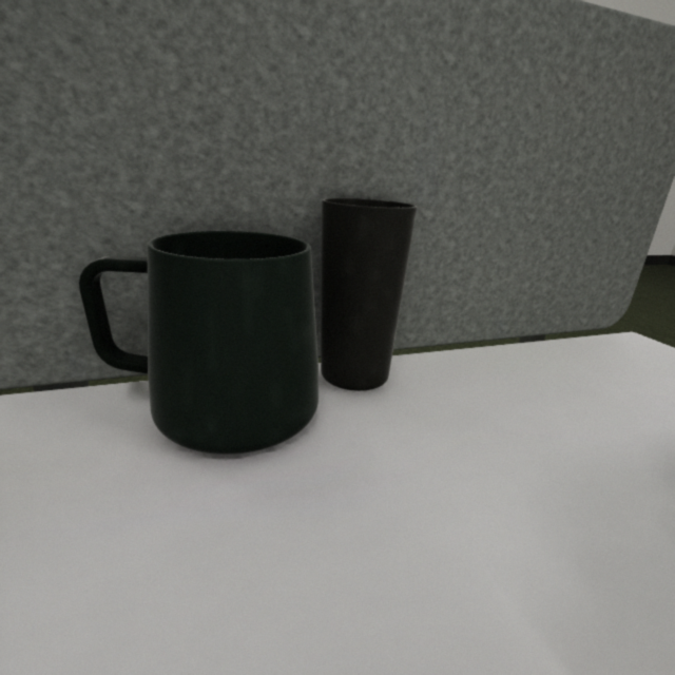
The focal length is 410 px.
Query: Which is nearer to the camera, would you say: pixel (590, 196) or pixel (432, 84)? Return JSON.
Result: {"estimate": "pixel (432, 84)"}
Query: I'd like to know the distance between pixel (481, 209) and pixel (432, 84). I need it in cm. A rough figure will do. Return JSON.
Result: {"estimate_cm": 12}
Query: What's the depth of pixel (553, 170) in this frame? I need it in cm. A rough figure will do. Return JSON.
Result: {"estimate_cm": 41}
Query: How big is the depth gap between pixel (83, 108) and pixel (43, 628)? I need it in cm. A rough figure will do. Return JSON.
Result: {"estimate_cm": 11}
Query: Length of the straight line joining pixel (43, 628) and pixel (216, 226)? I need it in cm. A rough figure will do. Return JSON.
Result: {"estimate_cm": 26}
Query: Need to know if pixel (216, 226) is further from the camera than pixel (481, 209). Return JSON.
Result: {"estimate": false}
